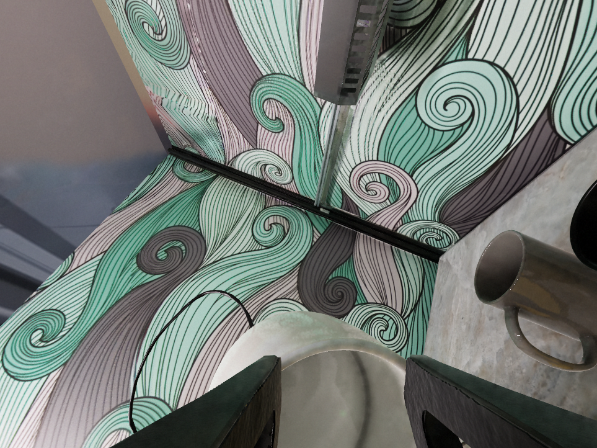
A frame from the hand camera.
(1) What is the distance that the fingertips are from the grey mug @ (531, 282)? (Unit: millimetres)
Solution: 254 millimeters
(2) How far must the jaws travel forward to reach the level of the spot at (504, 254)? (Unit: millimetres)
Solution: 241 millimeters
(3) Is the gap between the fingertips and the spot at (341, 406) smaller than 61 millimeters? Yes or no?
Solution: no
(4) Where does the spot at (504, 254) sit laterally compared with the fingertips? (Unit: millimetres)
Solution: right: 211 millimeters
